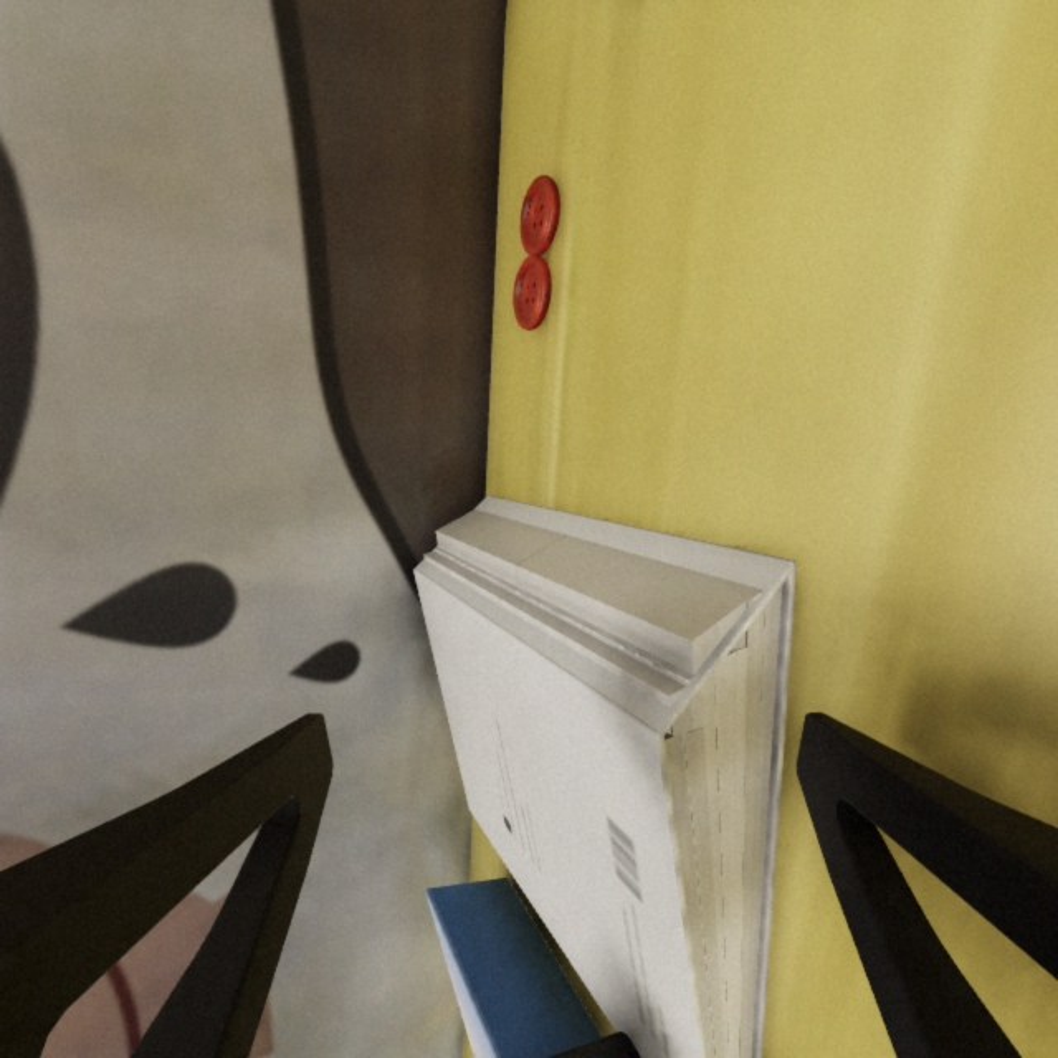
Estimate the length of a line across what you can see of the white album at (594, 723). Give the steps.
Actual size ≈ 16.9 cm
Endpoints: (577, 973), (608, 520)
Apparent size = sqrt((608 - 577)^2 + (973 - 520)^2) = 454 px
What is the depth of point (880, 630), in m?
0.122
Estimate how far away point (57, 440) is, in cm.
20.7
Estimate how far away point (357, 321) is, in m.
0.254
